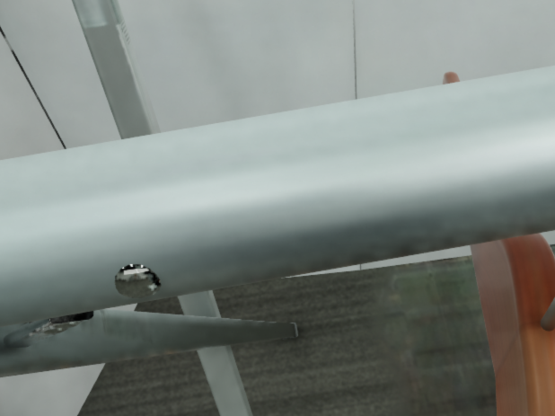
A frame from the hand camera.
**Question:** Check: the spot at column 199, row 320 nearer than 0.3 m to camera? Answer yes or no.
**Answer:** no

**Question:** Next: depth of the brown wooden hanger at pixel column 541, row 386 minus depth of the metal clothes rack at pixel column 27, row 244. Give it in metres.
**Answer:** Just about 0.067 m.

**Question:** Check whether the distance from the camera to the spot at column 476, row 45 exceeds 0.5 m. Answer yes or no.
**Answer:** yes

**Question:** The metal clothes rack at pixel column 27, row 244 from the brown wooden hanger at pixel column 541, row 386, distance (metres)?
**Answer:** Estimated: 0.123 m.

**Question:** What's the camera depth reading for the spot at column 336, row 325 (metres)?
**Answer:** 1.430 m or so.

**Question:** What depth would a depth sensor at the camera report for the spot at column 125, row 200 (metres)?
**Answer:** Estimated at 0.108 m.

